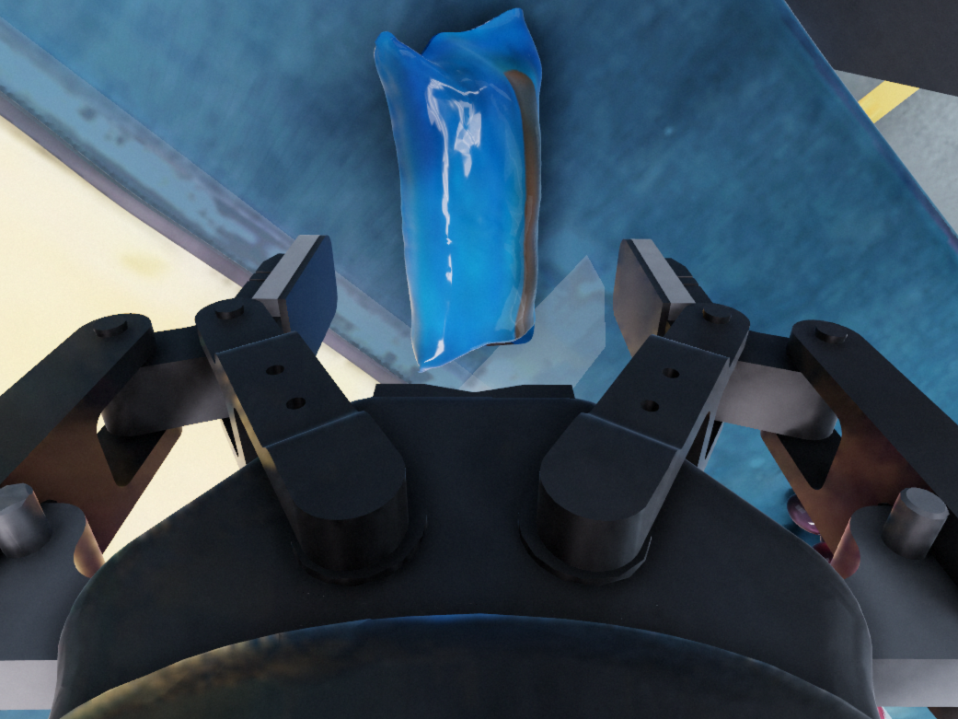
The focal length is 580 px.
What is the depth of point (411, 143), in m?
0.168
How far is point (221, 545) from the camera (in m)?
0.064
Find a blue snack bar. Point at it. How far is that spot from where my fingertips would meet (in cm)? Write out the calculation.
Where the fingertips would meet: at (475, 267), depth ~ 15.4 cm
Blue snack bar: at (491, 214), depth ~ 17.6 cm
Forward = object depth - fingertip depth = 17.6 - 15.4 = 2.2 cm
Right of the fingertips ~ 0.4 cm
Down from the fingertips ~ -1.8 cm
Distance = sqrt(forward**2 + right**2 + down**2) = sqrt(2.2**2 + 0.4**2 + (-1.8)**2) = 2.9 cm
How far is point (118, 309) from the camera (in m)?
0.228
